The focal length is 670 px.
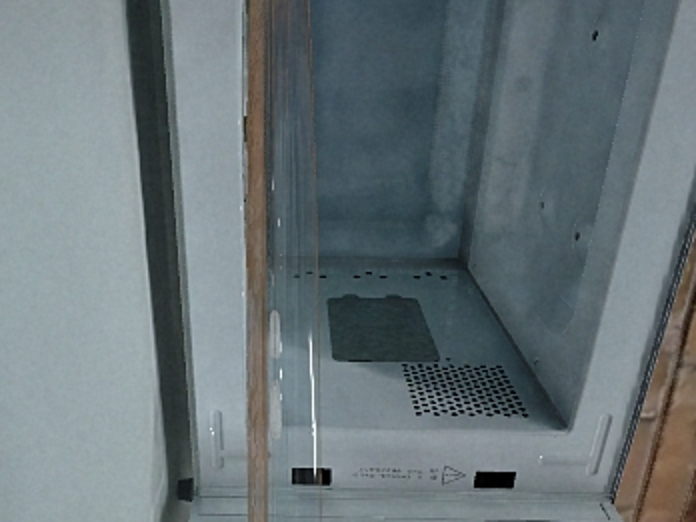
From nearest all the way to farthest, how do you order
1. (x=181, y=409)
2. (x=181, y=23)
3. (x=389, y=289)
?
1. (x=181, y=23)
2. (x=181, y=409)
3. (x=389, y=289)

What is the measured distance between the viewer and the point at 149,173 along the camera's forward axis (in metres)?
0.340

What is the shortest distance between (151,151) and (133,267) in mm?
74

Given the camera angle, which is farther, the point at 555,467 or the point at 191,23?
the point at 555,467

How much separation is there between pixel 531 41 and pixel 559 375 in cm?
24.8

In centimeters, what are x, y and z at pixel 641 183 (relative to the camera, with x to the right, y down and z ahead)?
(13.0, -3.3, 32.5)

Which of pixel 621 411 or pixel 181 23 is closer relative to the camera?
pixel 181 23

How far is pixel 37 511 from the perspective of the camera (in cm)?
17.9

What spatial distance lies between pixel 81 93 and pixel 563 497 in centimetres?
32.8

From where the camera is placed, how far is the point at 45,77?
19.6 cm

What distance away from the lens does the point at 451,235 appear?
0.603 metres

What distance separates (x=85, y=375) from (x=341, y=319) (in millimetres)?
282

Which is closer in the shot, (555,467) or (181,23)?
(181,23)

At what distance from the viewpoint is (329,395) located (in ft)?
1.301

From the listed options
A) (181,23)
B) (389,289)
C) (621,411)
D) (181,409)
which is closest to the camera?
(181,23)

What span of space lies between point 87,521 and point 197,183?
0.156 metres

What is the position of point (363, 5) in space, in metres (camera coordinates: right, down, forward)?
(0.009, -0.196, 0.550)

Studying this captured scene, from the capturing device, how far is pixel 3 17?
168 mm

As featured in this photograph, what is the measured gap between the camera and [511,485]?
390 mm

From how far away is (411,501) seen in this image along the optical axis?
14.77 inches

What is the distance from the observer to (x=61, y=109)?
20.9 cm

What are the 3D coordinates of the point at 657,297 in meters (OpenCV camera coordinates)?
(0.149, 0.020, 0.346)

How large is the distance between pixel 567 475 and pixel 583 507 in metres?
0.020
